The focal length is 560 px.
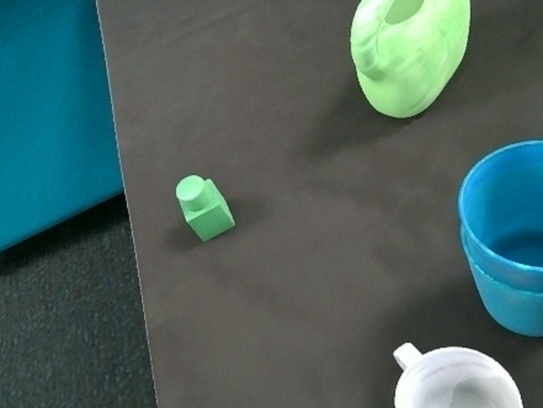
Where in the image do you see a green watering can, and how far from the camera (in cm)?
(398,27), 43.0 cm

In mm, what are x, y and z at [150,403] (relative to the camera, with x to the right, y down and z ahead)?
(-224, 370, 1031)

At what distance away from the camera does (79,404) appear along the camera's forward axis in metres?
1.077

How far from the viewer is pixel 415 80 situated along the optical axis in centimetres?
44.2

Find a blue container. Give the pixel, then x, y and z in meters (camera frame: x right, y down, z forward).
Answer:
(526, 237), at (0.160, 0.021, 0.361)

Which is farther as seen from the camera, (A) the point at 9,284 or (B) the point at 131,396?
(A) the point at 9,284

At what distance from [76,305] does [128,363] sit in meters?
0.211

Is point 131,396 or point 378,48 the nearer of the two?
point 378,48

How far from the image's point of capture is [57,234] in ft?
4.449

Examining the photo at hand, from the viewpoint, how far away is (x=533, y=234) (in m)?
0.359

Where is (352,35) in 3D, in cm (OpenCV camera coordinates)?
(5.8, -12.2, 40.8)

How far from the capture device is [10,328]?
123.9cm

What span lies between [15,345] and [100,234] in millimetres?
303

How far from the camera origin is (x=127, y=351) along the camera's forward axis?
1109 millimetres

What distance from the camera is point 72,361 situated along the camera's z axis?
1.137m

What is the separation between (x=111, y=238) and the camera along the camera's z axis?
4.237 feet

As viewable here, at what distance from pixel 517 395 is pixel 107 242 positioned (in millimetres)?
1117

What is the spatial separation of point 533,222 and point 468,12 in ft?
0.661

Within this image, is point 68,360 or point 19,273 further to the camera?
point 19,273
